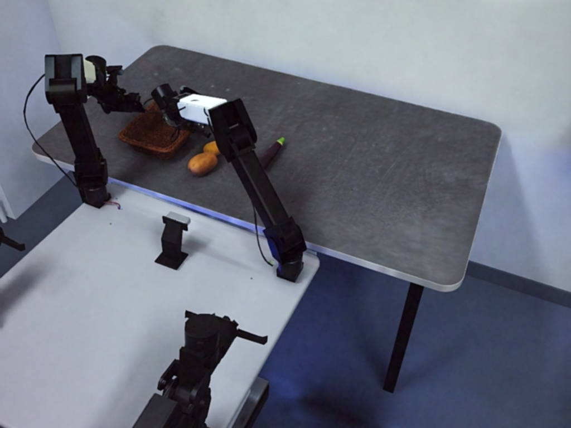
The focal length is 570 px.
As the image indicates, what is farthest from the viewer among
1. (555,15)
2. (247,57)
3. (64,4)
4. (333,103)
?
(64,4)

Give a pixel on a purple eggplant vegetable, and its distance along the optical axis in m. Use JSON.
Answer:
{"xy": [268, 154], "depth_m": 1.746}

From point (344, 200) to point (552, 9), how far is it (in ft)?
2.68

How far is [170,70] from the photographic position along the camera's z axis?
2159 millimetres

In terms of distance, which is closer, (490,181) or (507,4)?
(507,4)

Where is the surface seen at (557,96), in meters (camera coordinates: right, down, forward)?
(0.860, -0.371, 1.794)

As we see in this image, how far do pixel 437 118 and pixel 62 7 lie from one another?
1643mm

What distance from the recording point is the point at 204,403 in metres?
1.00

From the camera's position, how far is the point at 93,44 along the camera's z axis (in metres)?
2.49

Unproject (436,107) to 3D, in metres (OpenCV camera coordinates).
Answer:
(0.531, -0.374, 1.992)

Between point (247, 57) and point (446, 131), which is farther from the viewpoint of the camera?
point (247, 57)

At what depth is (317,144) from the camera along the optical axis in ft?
6.05

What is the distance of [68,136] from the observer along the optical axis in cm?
144.4

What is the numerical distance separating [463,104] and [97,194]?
123.1 centimetres

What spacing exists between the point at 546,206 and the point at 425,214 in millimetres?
708

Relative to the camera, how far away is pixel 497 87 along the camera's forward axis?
185.8 centimetres

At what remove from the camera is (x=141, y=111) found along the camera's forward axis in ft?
5.82

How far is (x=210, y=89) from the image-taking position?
2.07 metres
